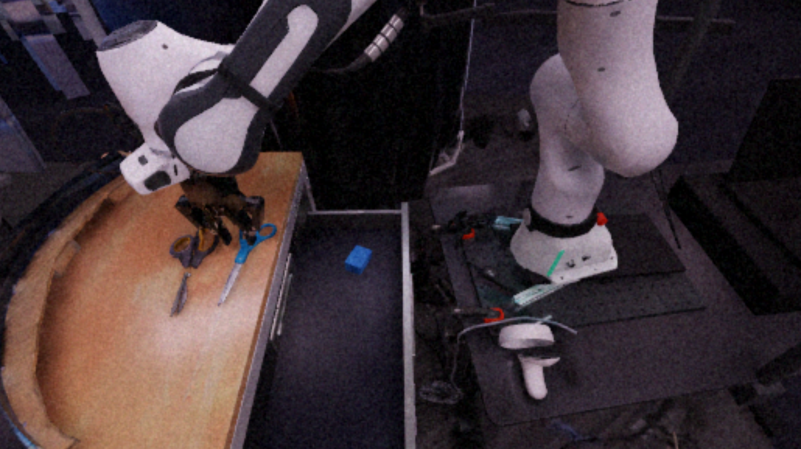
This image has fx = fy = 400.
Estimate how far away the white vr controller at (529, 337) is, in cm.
67.7
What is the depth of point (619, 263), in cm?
83.9
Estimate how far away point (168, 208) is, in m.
0.81
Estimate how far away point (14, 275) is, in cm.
61.5
